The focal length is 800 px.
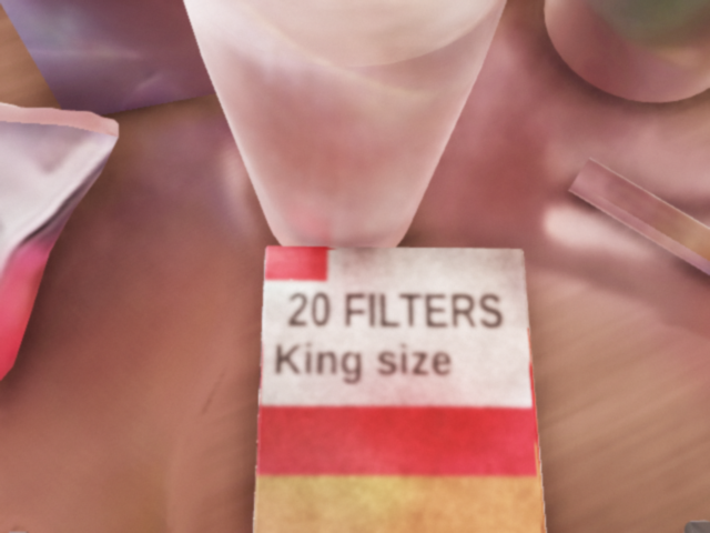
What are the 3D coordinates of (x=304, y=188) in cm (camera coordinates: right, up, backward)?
(-0.9, 1.5, -15.0)

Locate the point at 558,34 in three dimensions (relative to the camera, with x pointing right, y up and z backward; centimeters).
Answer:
(5.6, 6.3, -21.9)

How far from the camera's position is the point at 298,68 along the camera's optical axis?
109 millimetres

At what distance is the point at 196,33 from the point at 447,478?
97mm

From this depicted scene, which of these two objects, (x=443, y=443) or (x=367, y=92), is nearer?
(x=367, y=92)

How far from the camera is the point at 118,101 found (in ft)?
0.70

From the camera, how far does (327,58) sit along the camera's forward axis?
10.5cm

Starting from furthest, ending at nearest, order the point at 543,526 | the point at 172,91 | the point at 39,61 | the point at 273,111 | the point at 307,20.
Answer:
the point at 172,91
the point at 39,61
the point at 543,526
the point at 273,111
the point at 307,20

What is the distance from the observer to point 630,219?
20.3 centimetres

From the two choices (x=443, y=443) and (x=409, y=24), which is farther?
(x=443, y=443)

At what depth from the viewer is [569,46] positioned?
21.6 cm

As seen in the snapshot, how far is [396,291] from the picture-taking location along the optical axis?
6.89 inches

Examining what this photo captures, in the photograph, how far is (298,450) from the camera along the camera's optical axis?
16.2 cm

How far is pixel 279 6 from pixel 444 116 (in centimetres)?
4.4

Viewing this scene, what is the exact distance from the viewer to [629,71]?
20.7 cm

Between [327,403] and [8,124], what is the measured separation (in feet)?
0.29
